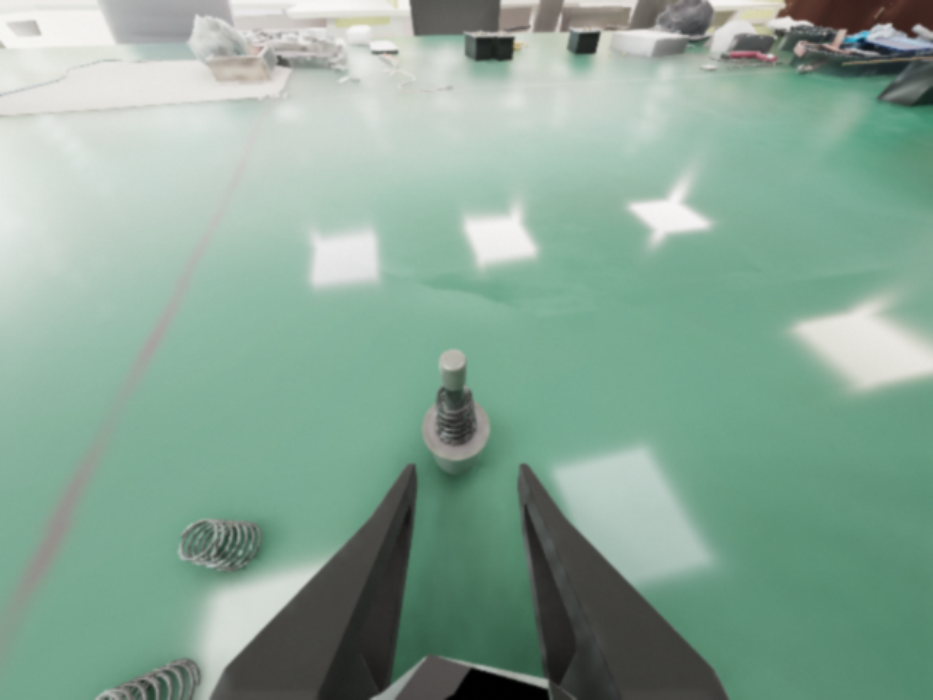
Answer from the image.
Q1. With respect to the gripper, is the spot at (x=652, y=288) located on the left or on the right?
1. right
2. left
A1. 1

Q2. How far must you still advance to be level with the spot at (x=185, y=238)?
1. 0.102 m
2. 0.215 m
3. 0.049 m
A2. 2

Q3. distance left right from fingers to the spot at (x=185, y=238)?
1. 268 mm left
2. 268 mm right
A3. 1

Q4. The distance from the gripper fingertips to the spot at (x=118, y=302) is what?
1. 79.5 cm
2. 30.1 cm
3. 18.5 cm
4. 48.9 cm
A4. 2

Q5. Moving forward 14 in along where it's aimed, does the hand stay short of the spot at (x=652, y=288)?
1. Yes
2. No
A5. 2

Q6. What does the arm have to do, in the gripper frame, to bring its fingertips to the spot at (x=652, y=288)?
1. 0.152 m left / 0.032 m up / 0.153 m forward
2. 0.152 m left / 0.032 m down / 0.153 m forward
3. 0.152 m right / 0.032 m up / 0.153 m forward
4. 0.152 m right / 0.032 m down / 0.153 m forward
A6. 3

